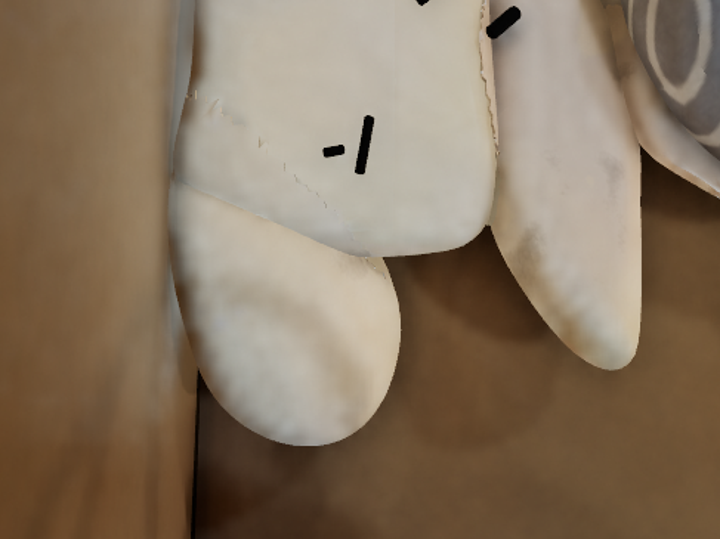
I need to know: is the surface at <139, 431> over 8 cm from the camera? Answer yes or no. Yes
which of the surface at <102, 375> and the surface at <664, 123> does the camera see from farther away The surface at <664, 123>
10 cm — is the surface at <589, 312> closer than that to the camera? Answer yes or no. No
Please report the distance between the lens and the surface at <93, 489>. 13.2 cm
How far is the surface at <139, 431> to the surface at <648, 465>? 16.7 cm
